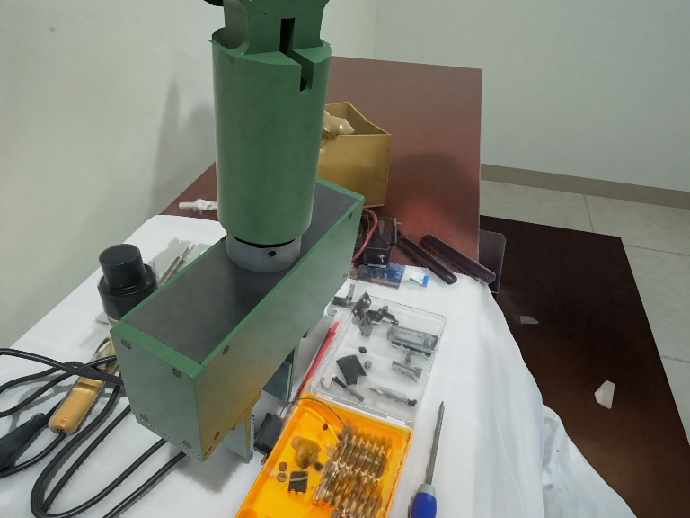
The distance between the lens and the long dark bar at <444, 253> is 21 inches.
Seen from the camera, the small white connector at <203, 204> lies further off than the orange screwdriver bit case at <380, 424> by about 10 inches.
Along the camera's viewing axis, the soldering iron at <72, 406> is 14 inches out.
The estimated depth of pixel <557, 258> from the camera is 70 inches.
